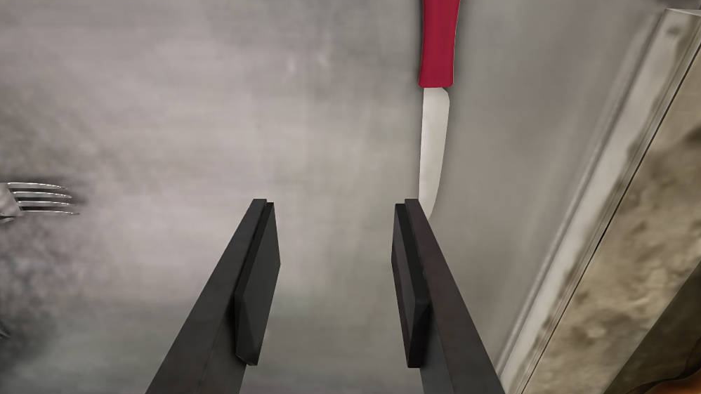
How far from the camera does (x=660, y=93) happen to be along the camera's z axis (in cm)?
18.5

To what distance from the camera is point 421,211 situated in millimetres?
110

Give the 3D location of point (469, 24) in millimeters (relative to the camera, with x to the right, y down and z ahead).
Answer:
(58, -85, 186)

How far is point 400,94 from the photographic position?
20.6 cm

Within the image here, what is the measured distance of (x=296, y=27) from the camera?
187mm

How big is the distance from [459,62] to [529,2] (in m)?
0.04

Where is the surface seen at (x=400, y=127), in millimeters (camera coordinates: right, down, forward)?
(28, -40, 217)

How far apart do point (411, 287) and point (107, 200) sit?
232 mm

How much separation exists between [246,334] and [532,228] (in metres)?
0.23

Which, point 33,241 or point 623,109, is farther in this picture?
point 33,241

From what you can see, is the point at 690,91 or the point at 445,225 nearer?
the point at 690,91

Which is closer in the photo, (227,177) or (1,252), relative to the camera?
(227,177)

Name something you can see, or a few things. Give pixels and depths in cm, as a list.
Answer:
- steel fork (8, 199): 23.9 cm
- red handled knife (437, 72): 19.3 cm

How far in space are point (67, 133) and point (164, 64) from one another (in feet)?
0.25

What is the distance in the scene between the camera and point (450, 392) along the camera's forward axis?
65mm

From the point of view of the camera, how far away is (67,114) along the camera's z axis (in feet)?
0.69

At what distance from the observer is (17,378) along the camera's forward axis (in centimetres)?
35.6

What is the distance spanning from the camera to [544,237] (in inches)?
10.38
